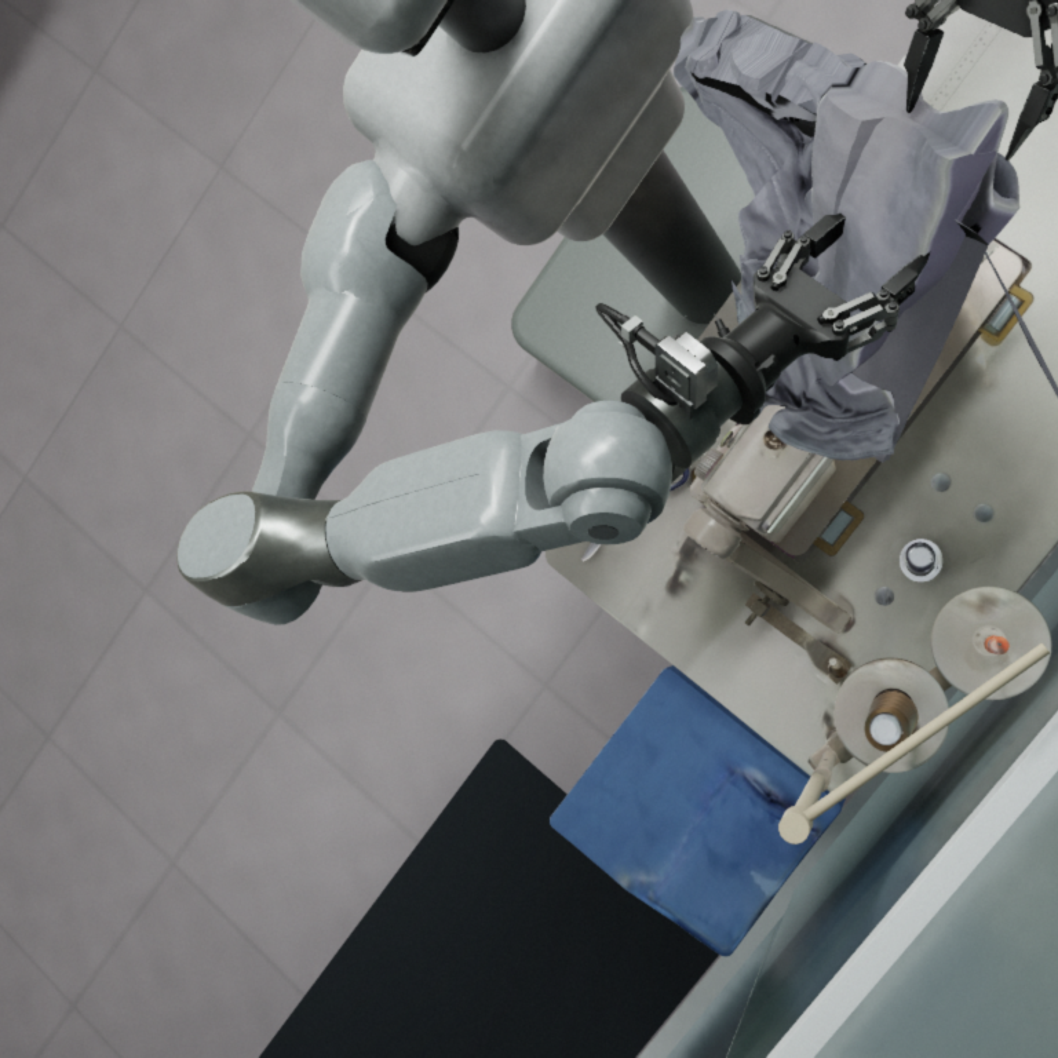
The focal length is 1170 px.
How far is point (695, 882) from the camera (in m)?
1.623
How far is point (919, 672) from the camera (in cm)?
132.6
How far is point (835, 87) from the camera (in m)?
0.925
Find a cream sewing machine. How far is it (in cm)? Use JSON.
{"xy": [715, 537], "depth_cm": 138.5}
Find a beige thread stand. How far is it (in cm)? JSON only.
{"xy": [958, 617], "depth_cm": 132.3}
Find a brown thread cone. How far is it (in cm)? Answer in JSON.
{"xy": [885, 733], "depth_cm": 122.0}
